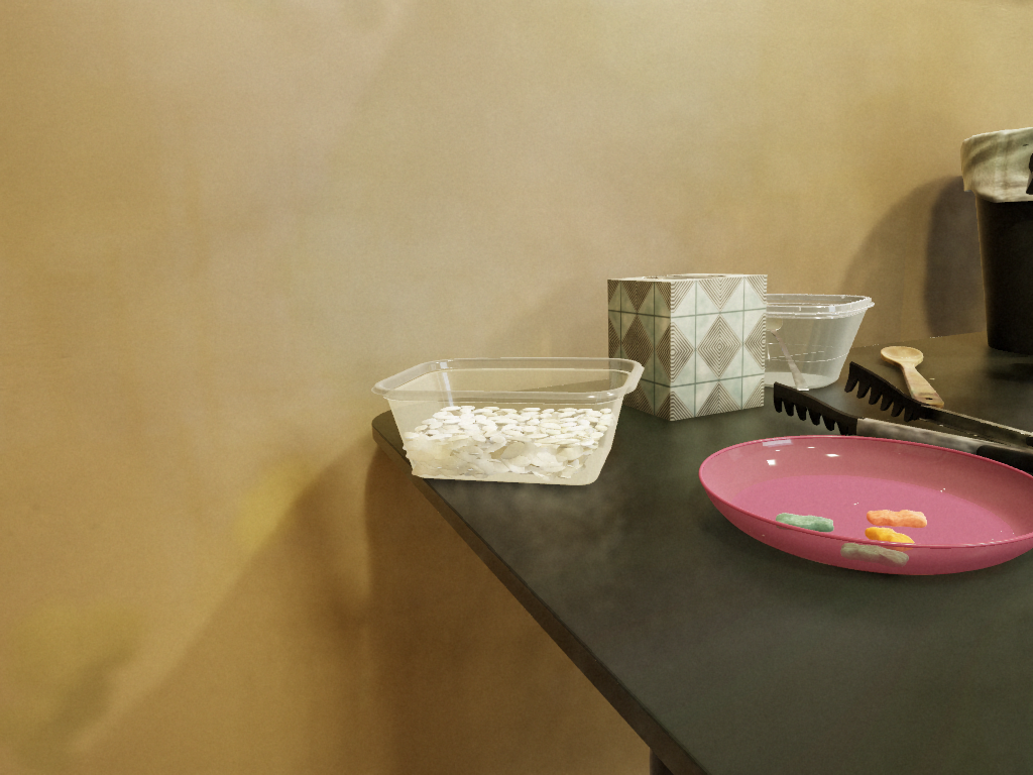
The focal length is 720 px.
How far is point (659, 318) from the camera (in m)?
0.665
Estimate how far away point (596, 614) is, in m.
0.332
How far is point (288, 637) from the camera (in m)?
0.787
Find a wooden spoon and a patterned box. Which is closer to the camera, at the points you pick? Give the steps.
Wooden spoon: at (911, 360), depth ~ 86.2 cm
Patterned box: at (661, 316), depth ~ 66.1 cm
Comparison: 66.1 < 86.2
Closer to the camera: patterned box
